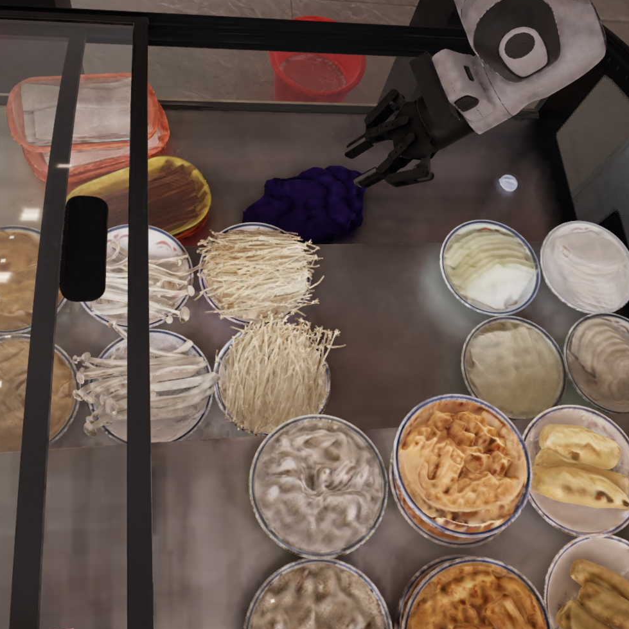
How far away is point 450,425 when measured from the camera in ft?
2.30

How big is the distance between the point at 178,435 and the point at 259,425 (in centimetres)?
9.1

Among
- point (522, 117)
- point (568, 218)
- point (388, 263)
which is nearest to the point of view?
point (388, 263)

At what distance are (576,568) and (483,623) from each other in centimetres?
12.9

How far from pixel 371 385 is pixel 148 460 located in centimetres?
39.9

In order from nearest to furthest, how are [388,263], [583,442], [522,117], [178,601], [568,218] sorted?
[178,601] < [583,442] < [388,263] < [568,218] < [522,117]

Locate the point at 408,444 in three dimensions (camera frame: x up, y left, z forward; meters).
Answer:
(-0.126, -0.091, 0.687)

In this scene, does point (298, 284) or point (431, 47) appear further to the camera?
point (431, 47)

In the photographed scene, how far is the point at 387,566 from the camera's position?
72.2 cm

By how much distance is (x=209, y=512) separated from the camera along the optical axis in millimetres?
711

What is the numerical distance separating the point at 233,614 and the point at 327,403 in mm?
276

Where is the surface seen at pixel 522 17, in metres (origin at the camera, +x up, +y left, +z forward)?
(0.311, -0.217, 0.738)

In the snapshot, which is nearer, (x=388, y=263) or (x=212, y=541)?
(x=212, y=541)

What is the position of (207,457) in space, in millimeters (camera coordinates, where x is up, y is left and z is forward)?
(-146, 110, 729)

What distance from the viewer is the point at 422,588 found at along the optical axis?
0.65 meters

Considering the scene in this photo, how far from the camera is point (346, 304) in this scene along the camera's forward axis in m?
0.92

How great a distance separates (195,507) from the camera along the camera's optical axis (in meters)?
0.71

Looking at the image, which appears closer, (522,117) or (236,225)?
(236,225)

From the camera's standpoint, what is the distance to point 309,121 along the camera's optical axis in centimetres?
113.4

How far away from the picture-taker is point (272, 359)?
32.32 inches

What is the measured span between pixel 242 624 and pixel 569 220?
795mm

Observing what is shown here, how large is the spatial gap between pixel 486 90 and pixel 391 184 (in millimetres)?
169

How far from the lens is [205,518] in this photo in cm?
70.8
